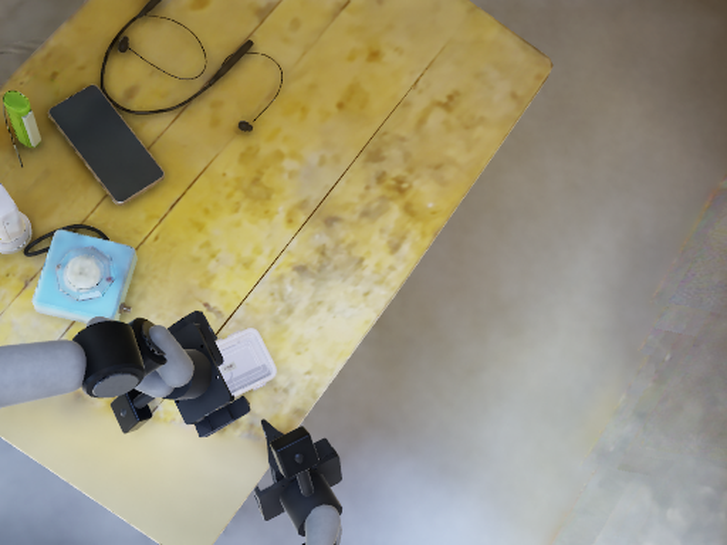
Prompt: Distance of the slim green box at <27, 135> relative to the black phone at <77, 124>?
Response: 0.2 ft.

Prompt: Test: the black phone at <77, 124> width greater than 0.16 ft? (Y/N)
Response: Y.

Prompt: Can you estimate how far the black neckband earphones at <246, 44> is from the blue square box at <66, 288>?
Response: 1.4 ft.

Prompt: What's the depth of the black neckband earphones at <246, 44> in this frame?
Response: 4.7 ft.

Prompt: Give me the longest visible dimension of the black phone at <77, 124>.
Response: 0.6 ft.

